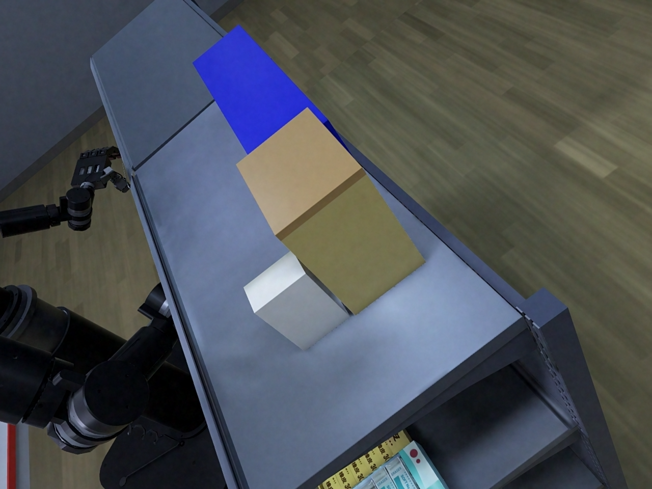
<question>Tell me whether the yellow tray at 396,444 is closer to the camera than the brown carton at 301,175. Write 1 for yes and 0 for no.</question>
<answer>0</answer>
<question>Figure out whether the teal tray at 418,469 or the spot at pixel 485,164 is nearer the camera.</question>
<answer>teal tray at 418,469</answer>
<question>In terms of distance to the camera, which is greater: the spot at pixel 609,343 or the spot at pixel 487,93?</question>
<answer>spot at pixel 487,93</answer>
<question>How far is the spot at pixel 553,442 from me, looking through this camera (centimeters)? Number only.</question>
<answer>67.7</answer>
